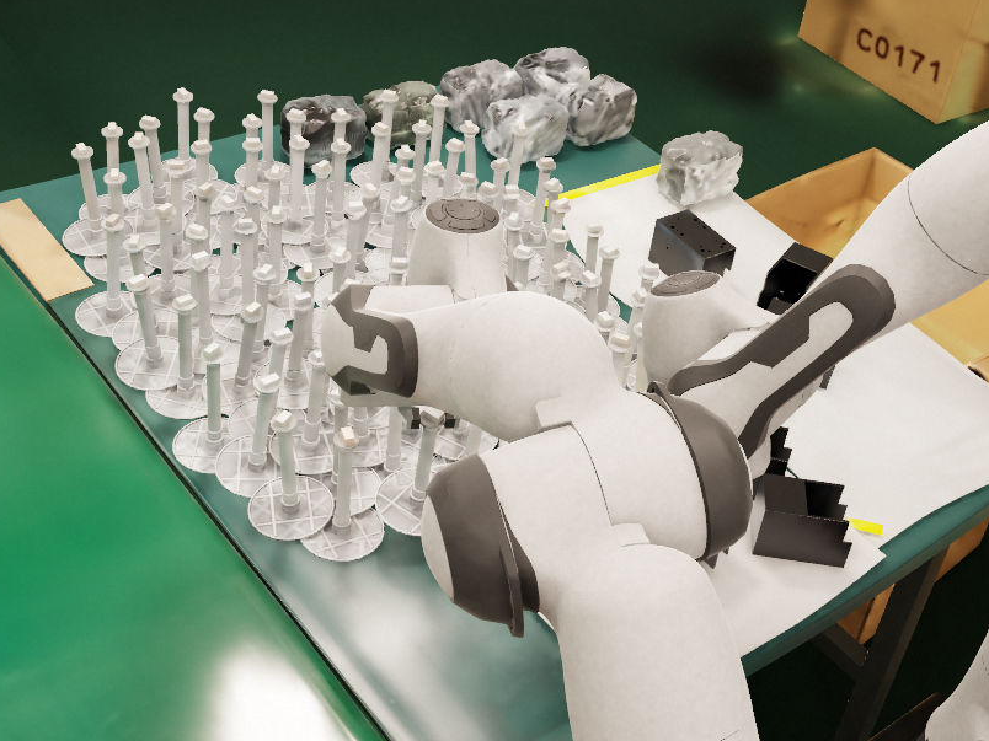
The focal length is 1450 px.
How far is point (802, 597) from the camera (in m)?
1.642
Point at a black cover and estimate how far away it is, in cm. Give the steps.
Position in the image: (817, 537)
Edges: (796, 561), (808, 479)
Apparent size = √((808 − 796)² + (561 − 479)²) = 83 px
Real size ≈ 9.6 cm
Depth = focal length × real size / apparent size = 1450 × 9.6 / 83 = 167.7 cm
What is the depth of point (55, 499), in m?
1.592
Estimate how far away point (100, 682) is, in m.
1.409
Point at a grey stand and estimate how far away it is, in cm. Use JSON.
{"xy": [158, 356], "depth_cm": 179.7}
